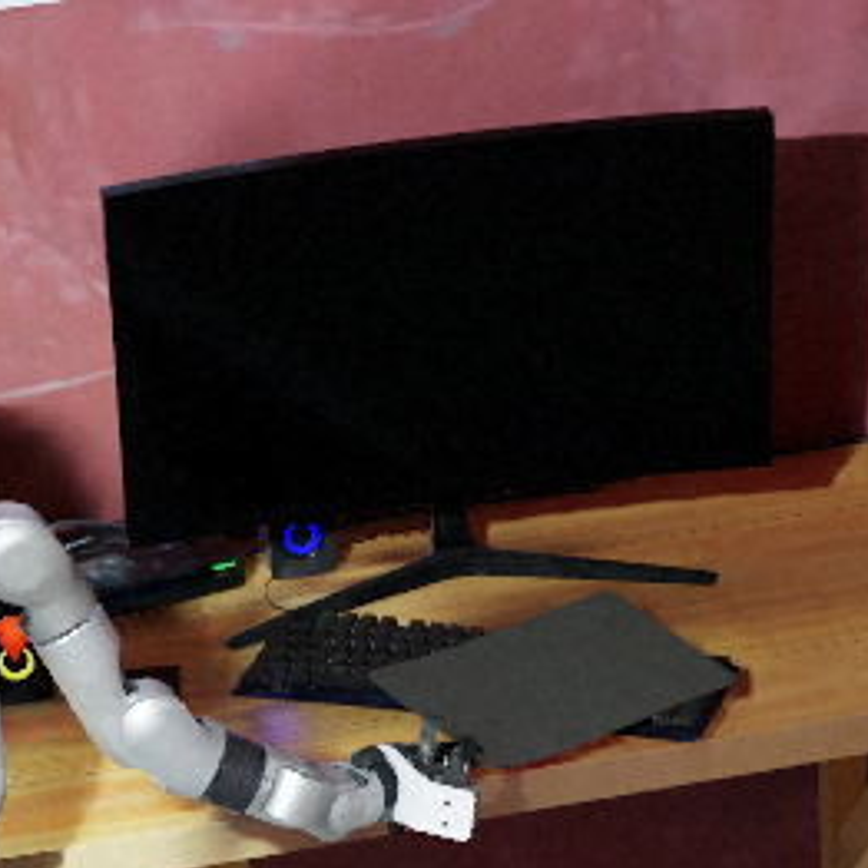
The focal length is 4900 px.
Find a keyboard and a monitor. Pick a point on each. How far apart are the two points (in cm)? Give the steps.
Keyboard: pixel (329, 670), depth ≈ 444.8 cm
Monitor: pixel (286, 385), depth ≈ 448.6 cm
Difference in the image plane ≈ 26.5 cm
Depth difference = 448.6 − 444.8 = 3.8 cm
Total distance = √(difference in the image plane² + depth difference²) = √(26.5² + 3.8²) = 26.8 cm
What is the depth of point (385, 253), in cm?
444.0
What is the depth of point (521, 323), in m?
4.506
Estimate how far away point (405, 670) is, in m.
4.401
